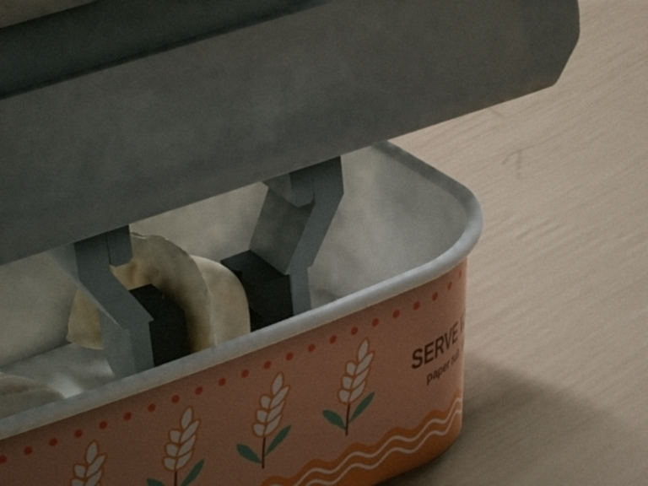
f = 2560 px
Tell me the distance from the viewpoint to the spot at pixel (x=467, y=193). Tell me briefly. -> Estimated at 23.5 in.
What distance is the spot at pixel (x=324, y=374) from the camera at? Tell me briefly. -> 22.2 in, roughly.
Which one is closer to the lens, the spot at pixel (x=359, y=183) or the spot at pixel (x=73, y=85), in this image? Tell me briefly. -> Should be the spot at pixel (x=73, y=85).
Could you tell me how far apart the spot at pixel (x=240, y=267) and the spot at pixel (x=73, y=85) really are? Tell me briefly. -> Around 3.2 in, point to point.
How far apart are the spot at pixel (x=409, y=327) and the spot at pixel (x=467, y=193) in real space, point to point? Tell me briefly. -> Somewhere around 1.6 in.
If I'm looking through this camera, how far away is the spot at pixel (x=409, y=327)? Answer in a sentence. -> I'd say 22.6 in.
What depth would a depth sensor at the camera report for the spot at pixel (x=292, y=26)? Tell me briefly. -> Around 22.4 in.
